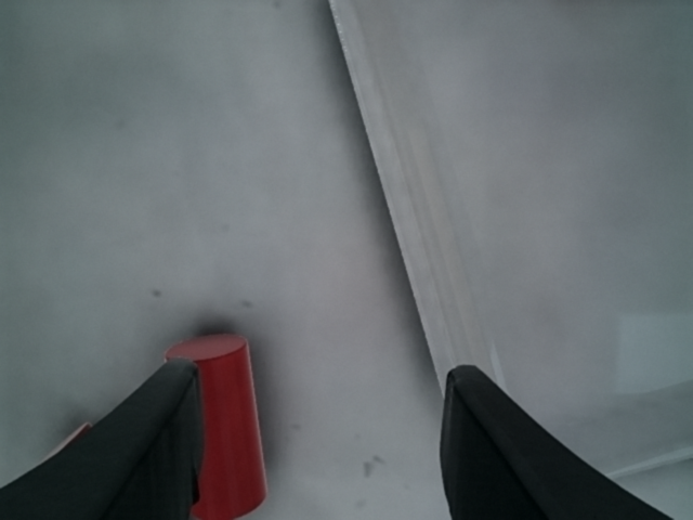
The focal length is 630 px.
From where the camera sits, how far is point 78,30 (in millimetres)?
179

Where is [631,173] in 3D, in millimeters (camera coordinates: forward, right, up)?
(182, 82, 25)

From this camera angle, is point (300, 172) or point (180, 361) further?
point (300, 172)

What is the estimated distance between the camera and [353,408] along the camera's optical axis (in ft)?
0.657

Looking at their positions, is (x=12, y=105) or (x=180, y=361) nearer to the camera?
(x=180, y=361)

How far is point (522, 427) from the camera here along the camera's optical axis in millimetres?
91

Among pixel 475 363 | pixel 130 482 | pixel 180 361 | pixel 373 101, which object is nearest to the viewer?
pixel 130 482

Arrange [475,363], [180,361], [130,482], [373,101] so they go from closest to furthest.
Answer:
[130,482], [180,361], [373,101], [475,363]

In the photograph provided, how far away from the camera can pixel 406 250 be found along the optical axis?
17.7 cm

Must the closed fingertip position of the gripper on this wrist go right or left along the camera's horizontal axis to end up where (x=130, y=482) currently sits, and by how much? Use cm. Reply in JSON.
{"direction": "left", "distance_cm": 2.3}

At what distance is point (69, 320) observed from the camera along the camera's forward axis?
19.5cm

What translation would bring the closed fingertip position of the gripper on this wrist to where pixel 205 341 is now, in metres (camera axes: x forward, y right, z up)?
(0.070, -0.038, 0.003)

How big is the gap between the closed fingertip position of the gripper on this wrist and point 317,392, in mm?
83

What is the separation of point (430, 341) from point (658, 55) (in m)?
0.102

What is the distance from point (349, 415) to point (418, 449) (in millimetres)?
25

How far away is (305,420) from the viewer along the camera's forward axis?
7.91 inches

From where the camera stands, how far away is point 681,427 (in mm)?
190

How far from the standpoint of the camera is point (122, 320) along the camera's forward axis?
0.640ft

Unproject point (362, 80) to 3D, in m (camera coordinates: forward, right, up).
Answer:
(0.168, 0.004, 0.048)

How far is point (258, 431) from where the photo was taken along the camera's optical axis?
188 millimetres

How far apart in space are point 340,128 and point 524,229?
0.062 m

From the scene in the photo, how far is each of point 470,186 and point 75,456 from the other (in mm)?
132

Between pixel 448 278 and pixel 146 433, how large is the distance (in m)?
0.114

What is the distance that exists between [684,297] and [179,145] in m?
0.157

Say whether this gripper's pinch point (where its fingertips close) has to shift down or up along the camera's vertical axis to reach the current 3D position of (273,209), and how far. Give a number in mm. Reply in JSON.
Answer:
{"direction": "up", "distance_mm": 43}

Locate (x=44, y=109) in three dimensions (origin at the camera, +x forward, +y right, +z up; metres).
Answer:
(0.183, -0.088, 0.044)
